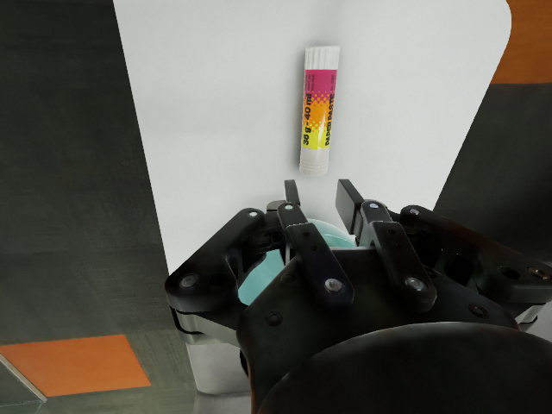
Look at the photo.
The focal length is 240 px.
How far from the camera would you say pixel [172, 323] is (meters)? Depth: 1.338 m.
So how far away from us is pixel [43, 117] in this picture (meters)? Depth: 0.782 m.
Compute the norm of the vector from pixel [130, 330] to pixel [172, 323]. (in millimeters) Around 236 mm.
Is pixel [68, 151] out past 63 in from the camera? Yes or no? No
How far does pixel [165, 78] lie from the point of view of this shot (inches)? 8.8 in.
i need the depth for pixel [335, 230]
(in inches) Roughly 10.2 in from the viewpoint.
